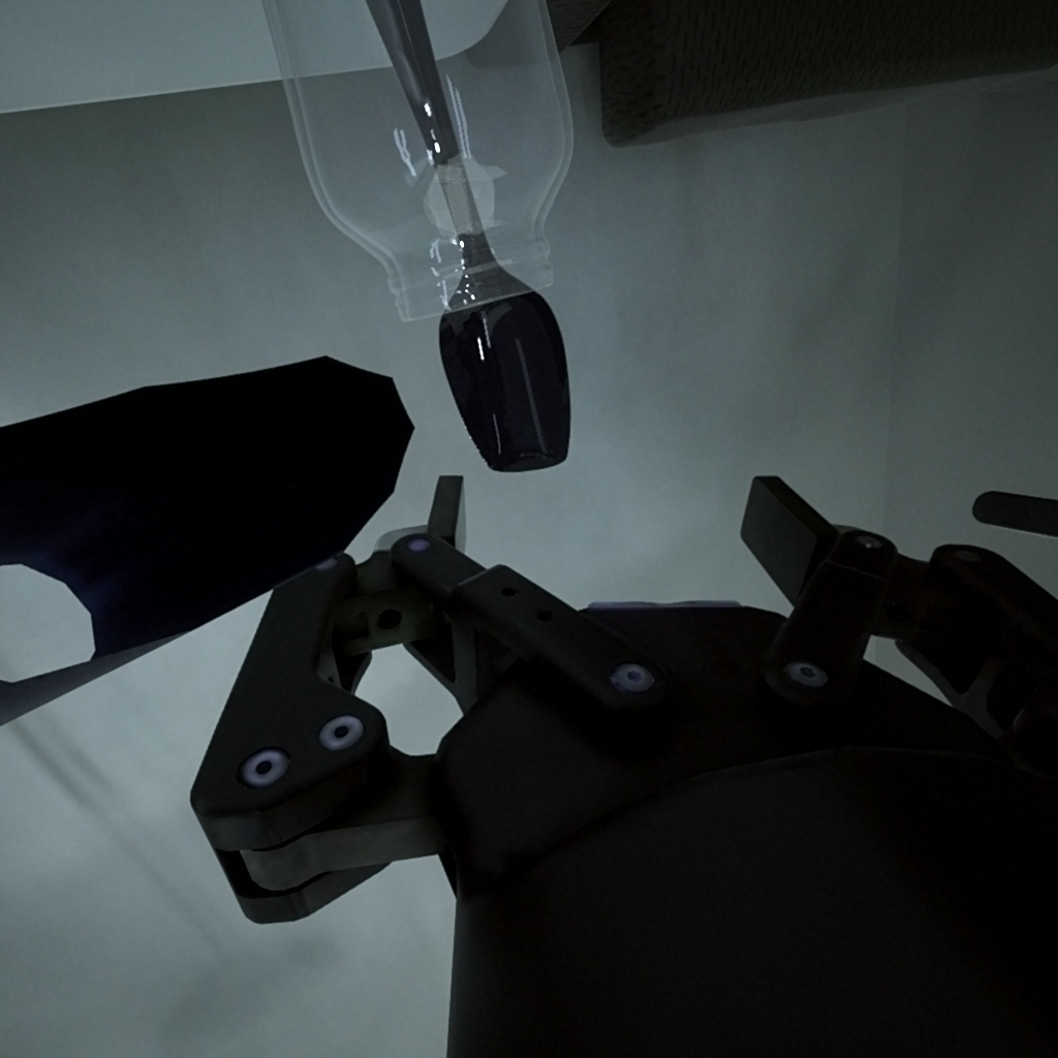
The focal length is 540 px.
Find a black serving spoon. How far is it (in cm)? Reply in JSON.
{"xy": [515, 350], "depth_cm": 23.8}
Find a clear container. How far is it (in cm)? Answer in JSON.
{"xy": [452, 165], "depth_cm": 15.0}
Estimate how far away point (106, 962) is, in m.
0.78
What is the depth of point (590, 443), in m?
0.82
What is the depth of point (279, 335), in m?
0.62
